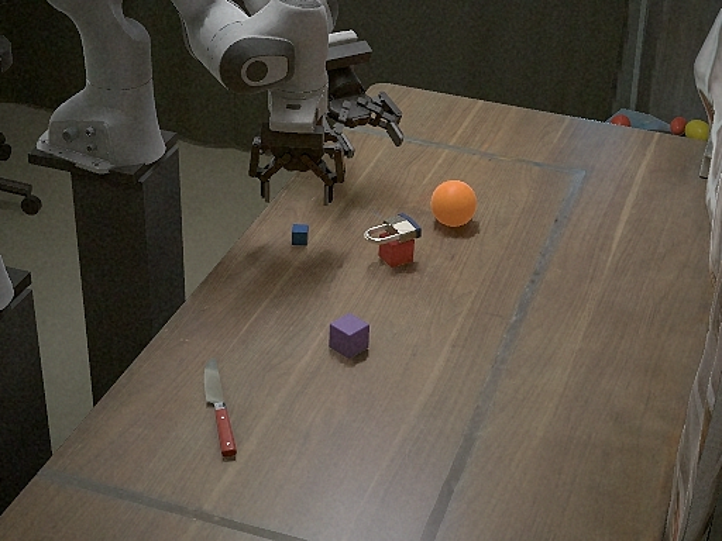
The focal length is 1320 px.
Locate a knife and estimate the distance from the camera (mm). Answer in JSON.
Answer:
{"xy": [213, 376], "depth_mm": 1792}

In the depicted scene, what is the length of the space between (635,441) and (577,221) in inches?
22.18

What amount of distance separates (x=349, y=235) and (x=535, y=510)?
2.208 feet

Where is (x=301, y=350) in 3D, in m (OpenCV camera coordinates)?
(-0.084, 0.112, 1.856)

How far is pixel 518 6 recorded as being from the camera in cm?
367.1

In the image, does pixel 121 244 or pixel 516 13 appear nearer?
pixel 121 244

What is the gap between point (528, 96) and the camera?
12.446ft

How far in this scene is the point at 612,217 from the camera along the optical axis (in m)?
2.201

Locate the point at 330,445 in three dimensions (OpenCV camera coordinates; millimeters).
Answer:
(-39, 224, 1683)

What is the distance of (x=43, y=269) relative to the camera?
3.611 meters

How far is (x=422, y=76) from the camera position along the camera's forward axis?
3.884 metres

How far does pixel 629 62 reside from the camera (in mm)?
3599

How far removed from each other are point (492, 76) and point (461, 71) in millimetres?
91

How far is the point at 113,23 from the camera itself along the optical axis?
83.72 inches

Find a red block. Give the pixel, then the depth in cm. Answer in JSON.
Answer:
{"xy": [394, 251], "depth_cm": 202.9}

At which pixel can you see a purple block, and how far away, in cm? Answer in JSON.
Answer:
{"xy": [350, 343], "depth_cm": 182.6}

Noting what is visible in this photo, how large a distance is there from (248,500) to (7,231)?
238.2cm

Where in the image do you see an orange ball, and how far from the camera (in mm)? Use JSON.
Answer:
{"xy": [449, 209], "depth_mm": 2113}

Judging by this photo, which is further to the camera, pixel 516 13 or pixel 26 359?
pixel 516 13

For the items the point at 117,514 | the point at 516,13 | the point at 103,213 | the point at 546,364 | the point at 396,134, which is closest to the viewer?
the point at 117,514

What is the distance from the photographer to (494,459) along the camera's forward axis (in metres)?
1.670
